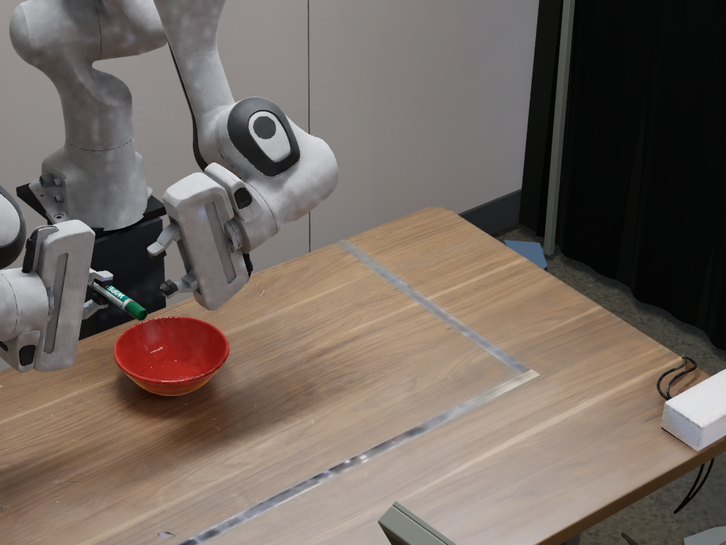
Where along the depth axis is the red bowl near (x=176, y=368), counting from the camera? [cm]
Roughly 238 centimeters from the viewpoint.
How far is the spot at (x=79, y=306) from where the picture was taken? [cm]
I'd estimate 213 centimeters.
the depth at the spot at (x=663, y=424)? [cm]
Somewhere near 229 centimeters.
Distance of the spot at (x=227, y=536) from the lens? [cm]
209 centimeters, roughly.
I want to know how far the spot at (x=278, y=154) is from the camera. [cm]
Maybe 220 centimeters.
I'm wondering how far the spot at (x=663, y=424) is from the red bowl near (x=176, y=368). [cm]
Somewhere around 70 centimeters.
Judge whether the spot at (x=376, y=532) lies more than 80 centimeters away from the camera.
yes
